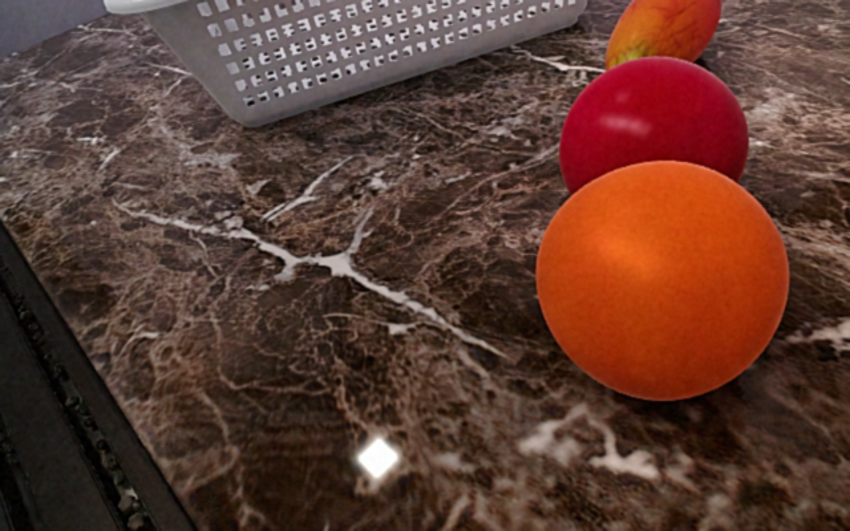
is the orange fake food at (x=623, y=286) over 31 mm wide
Answer in JSON.
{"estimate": true}
Of the grey plastic basket and the orange fake food at (x=623, y=286), which one is farther from the camera? Answer in JSON.
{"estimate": "grey plastic basket"}
